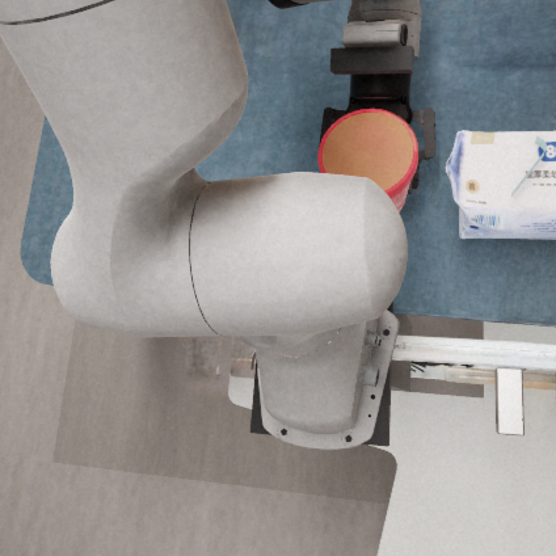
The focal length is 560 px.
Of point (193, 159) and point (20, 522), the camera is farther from point (20, 522).
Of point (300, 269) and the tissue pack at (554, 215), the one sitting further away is the tissue pack at (554, 215).
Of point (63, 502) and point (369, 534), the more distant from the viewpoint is point (63, 502).
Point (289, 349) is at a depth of 50.2 cm.
